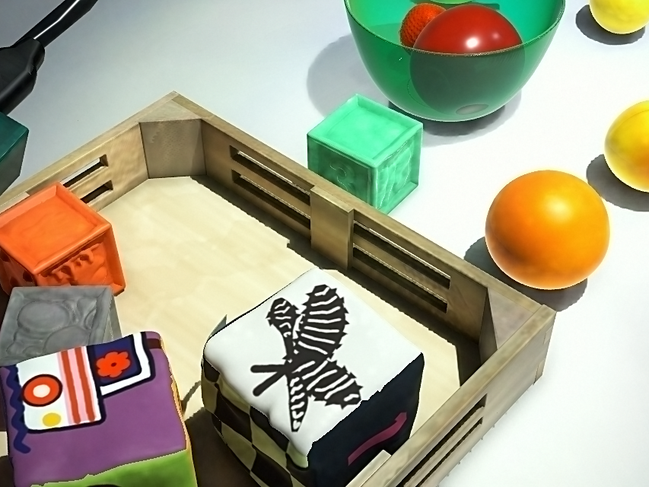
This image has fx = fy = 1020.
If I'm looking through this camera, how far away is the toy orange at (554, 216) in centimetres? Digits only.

57.6

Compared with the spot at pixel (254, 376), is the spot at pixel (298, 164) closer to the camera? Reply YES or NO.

NO

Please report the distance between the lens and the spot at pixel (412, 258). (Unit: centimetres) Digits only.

59.8

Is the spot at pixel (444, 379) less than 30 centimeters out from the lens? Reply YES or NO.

NO

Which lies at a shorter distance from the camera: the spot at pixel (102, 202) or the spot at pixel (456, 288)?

spot at pixel (456, 288)

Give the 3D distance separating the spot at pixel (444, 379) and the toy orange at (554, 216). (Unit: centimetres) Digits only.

11.0

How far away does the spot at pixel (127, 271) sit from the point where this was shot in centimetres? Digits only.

63.3

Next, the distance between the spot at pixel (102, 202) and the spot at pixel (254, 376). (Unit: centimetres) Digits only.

24.1

